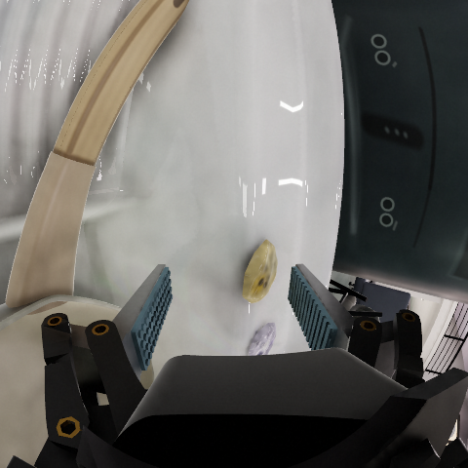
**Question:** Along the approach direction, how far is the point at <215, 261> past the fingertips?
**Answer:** 0.9cm.

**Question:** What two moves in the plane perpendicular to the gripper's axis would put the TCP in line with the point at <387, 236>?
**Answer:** Right 24.2cm, down 2.0cm.

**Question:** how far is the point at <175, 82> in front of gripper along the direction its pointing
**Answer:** 1.8cm.

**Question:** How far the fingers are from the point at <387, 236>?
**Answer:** 28.9cm.

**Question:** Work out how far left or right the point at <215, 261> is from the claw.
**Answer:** Left 0.9cm.

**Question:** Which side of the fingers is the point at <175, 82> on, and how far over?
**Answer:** Left 3.5cm.

